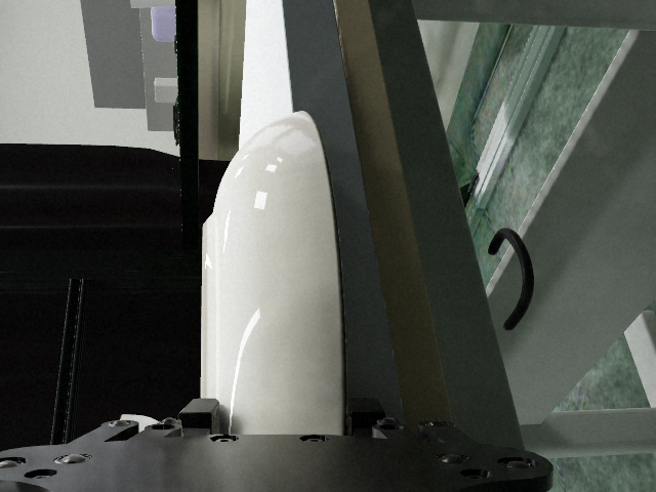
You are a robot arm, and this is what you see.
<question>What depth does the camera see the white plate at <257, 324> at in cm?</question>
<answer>18 cm</answer>
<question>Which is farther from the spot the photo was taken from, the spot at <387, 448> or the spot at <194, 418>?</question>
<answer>the spot at <194, 418></answer>
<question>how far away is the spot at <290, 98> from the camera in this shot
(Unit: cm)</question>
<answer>29 cm</answer>
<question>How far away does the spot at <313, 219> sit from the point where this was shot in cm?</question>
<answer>18 cm</answer>
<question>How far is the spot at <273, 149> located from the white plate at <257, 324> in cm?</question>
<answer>5 cm</answer>
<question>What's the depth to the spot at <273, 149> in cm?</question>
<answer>21 cm</answer>
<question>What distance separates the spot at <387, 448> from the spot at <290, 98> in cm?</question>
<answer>18 cm</answer>
